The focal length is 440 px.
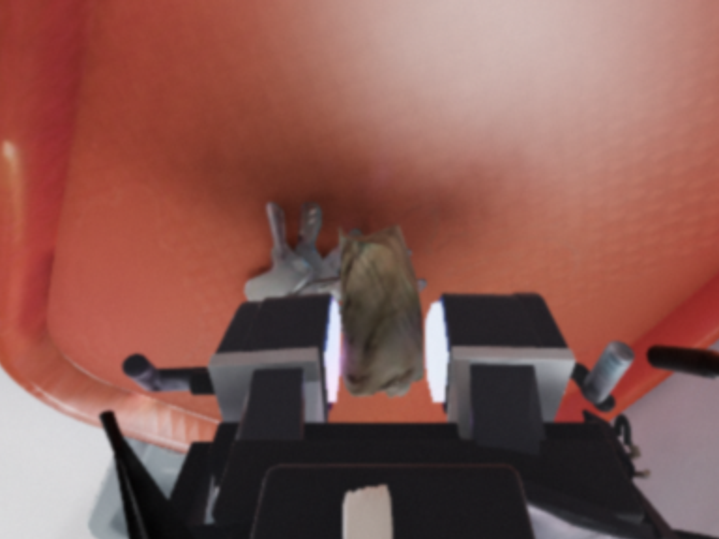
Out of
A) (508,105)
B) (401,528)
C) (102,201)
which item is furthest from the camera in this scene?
(102,201)

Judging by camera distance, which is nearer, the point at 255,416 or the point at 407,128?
the point at 255,416

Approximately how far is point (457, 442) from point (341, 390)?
17.1cm

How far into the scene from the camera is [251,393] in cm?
9.8

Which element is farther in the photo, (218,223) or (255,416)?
(218,223)

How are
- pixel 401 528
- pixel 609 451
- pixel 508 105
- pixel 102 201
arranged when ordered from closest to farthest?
pixel 401 528, pixel 609 451, pixel 508 105, pixel 102 201

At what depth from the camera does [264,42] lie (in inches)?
5.86

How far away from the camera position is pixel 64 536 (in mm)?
387

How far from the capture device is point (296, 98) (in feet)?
0.521

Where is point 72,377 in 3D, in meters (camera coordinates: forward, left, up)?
(0.249, 0.152, -0.057)

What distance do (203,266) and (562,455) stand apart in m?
0.168

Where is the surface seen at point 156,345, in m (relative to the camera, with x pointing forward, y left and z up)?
(0.237, 0.104, -0.039)

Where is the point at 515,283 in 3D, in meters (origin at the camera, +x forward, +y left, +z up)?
(0.201, -0.073, -0.006)

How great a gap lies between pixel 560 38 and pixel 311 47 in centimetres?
8.3

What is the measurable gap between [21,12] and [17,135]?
0.042m

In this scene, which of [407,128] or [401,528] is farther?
[407,128]

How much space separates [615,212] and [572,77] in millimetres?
61

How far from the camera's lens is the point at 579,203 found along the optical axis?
0.575 feet

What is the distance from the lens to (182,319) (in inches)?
8.88

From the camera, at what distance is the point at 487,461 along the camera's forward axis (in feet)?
0.271

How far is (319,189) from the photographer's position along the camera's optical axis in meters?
0.179

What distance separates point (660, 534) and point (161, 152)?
185 millimetres

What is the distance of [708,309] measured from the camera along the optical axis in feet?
0.636
